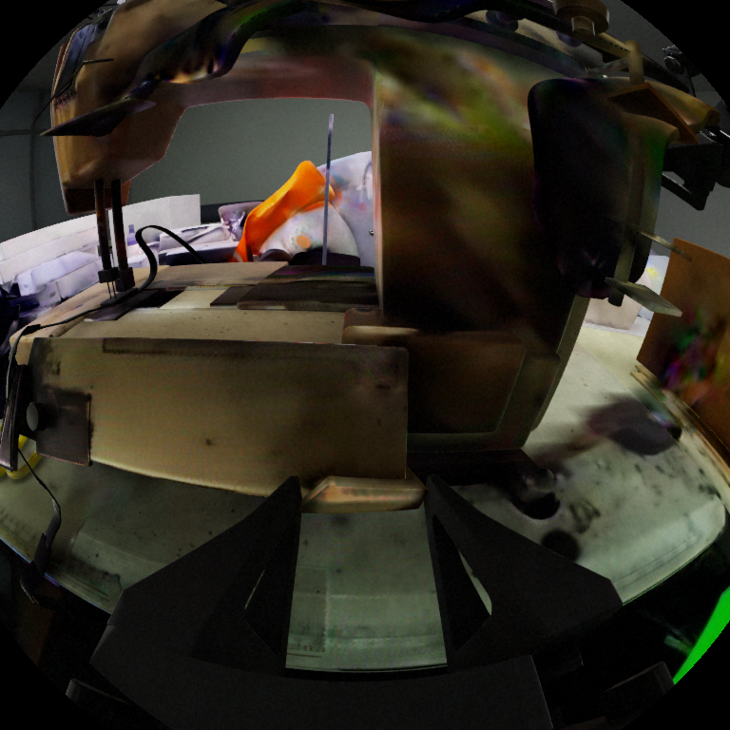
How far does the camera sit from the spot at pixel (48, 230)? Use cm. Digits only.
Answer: 34.3
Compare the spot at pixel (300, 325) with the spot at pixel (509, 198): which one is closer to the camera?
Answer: spot at pixel (509, 198)
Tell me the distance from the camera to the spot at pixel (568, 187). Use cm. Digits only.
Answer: 11.2
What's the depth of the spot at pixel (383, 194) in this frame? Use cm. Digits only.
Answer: 13.8
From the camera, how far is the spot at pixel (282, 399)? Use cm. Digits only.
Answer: 11.6
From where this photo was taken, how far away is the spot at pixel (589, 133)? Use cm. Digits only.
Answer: 8.3
